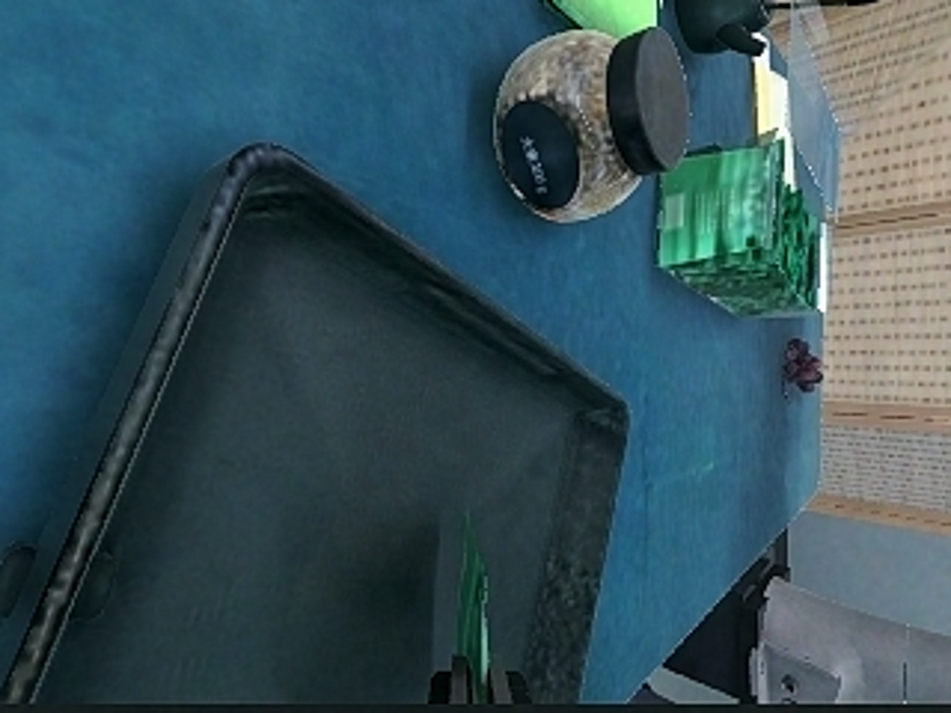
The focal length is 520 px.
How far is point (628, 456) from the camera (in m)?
0.410
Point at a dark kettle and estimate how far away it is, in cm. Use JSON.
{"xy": [726, 22], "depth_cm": 43.8}
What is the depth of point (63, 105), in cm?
14.8
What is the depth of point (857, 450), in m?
1.428
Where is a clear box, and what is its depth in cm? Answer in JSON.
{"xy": [696, 245], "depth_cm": 41.0}
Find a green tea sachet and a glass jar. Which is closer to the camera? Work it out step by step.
Green tea sachet: pixel (702, 203), depth ≈ 41.0 cm
Glass jar: pixel (545, 141), depth ≈ 25.9 cm
Comparison: 25.9 < 41.0
Closer: glass jar
